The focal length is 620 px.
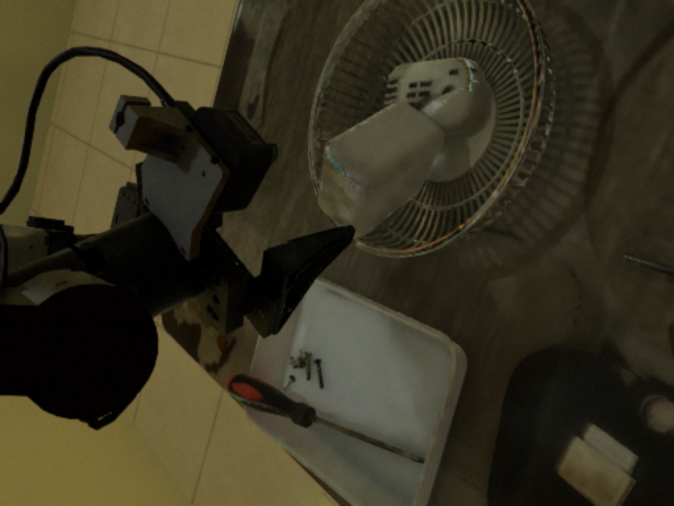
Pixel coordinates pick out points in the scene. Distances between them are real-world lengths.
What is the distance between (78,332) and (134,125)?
0.102 meters

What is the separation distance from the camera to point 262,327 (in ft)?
1.247

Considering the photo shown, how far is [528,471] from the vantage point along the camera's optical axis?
0.401 meters

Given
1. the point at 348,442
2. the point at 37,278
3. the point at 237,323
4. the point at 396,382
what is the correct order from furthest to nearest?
the point at 348,442
the point at 396,382
the point at 237,323
the point at 37,278

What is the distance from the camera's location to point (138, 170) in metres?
0.371

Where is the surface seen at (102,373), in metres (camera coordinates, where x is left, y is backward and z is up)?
(0.098, -0.259, -0.050)

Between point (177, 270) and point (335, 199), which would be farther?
point (335, 199)

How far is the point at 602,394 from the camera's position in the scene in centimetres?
37.2

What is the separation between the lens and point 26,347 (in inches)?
9.53

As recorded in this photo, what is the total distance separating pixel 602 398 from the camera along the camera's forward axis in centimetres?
37.1

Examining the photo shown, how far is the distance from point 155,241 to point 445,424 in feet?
0.778

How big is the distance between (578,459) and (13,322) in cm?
32.1

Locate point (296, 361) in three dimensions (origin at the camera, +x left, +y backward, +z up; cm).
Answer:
(3.8, -58.3, -10.2)

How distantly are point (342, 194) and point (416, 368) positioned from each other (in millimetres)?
146

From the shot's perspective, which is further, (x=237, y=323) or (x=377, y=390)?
(x=377, y=390)

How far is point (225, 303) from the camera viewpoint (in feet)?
1.150

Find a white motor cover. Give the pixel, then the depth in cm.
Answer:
(353,193), 43.6 cm

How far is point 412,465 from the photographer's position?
47.0 centimetres
